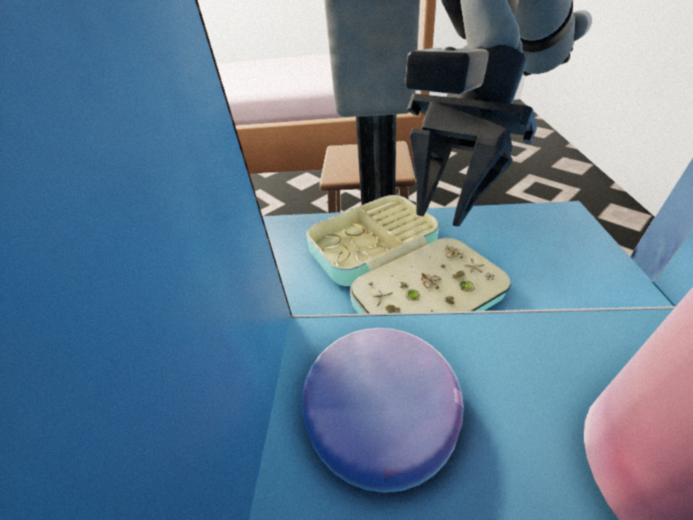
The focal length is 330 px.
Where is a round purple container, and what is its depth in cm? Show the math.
Position in the image: (411, 424)
Edges: (324, 350), (441, 467)
Size in the image = √((441 - 324)² + (467 - 350)²) = 165 px
True size ≈ 3.5 cm
Distance from the camera = focal length × true size / size in the image = 330 × 3.5 / 165 = 7.0 cm
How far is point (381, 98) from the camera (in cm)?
68.1
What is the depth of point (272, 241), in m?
0.49
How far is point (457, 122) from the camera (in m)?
0.28
